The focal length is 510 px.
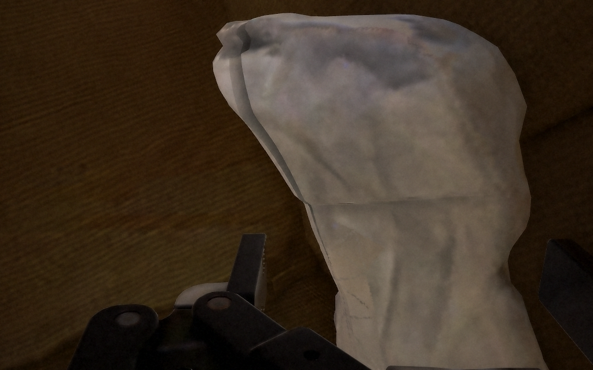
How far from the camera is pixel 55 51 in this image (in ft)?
1.00

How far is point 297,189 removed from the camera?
177 millimetres

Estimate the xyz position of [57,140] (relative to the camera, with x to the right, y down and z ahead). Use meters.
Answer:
(-0.135, -0.025, 0.287)

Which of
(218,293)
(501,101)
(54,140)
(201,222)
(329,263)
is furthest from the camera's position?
(201,222)

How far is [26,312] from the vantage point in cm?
28.0

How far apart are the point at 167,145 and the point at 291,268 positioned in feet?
0.36

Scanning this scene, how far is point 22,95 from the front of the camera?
11.33 inches

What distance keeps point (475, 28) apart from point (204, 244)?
201 millimetres

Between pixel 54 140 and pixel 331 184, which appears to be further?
pixel 54 140

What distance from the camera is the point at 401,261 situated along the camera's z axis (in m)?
0.16

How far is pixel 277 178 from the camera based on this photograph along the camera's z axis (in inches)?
13.07

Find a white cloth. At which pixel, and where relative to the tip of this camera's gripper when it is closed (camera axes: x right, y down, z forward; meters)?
[400,95], offset (-0.007, -0.044, -0.041)

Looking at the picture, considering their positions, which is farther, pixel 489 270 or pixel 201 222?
pixel 201 222

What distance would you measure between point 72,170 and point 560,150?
24.4 centimetres

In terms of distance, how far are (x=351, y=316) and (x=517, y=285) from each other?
0.07m

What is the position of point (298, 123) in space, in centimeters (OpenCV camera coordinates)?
(0.1, -1.8, 14.6)

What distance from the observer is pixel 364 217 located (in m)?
0.16

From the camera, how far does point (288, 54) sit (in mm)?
146
